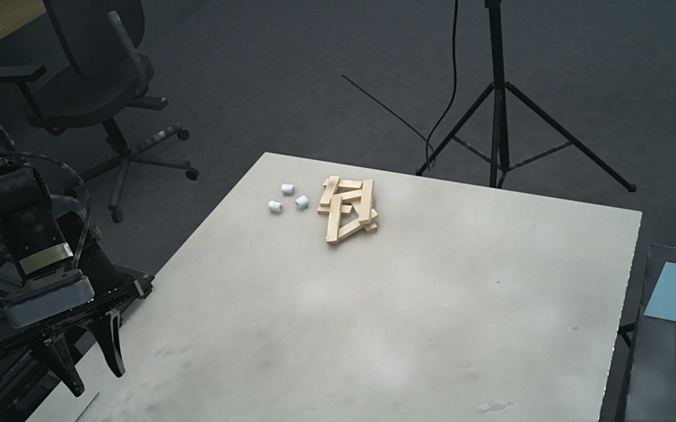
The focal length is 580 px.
Between pixel column 458, row 284 and pixel column 333, row 186, which is further from where the shot was taken?
pixel column 333, row 186
Estimate how far from the lens pixel column 9, row 314 is.
22.1 in
distance camera pixel column 342, row 404
28.9 in
Pixel column 312, row 218 is it farther from camera than pixel column 578, row 176? (yes/no)
no
Please tell me the depth of pixel column 218, row 216 as seen from the camera.
42.1 in
Pixel column 9, row 314 and pixel column 458, row 284: distance?
22.3 in
Estimate the distance that separates pixel column 578, row 176 and pixel column 218, row 216.
56.3 in
